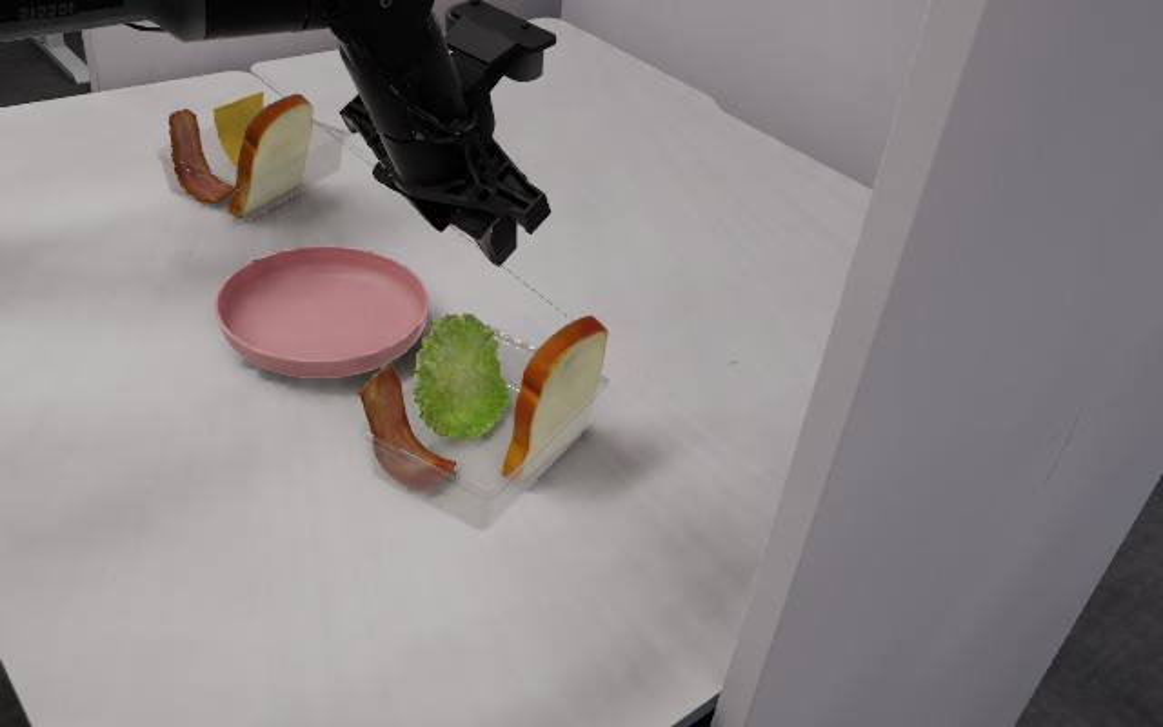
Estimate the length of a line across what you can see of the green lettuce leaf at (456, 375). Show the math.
Physical size ≈ 11.0 cm
Edges: (444, 318), (471, 437)
Size in the image = √((471 − 444)² + (437 − 318)²) = 122 px
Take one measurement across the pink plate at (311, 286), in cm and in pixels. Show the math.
Physical size ≈ 20.7 cm
Edges: (214, 311), (428, 311)
Size in the image = 428 − 214 = 214 px
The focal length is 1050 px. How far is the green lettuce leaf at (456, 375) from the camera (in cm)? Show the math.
Depth = focal length × physical size ÷ size in the image = 1050 × 11.0 ÷ 122 = 94.7 cm
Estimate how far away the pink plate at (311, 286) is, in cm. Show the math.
Depth = focal length × physical size ÷ size in the image = 1050 × 20.7 ÷ 214 = 101.6 cm
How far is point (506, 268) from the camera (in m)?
1.190
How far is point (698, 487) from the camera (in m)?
0.927
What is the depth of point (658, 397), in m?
1.027
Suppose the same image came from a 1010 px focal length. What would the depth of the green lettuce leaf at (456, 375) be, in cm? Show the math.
Depth = focal length × physical size ÷ size in the image = 1010 × 11.0 ÷ 122 = 91.1 cm
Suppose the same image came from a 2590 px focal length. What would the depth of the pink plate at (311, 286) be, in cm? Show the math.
Depth = focal length × physical size ÷ size in the image = 2590 × 20.7 ÷ 214 = 250.5 cm
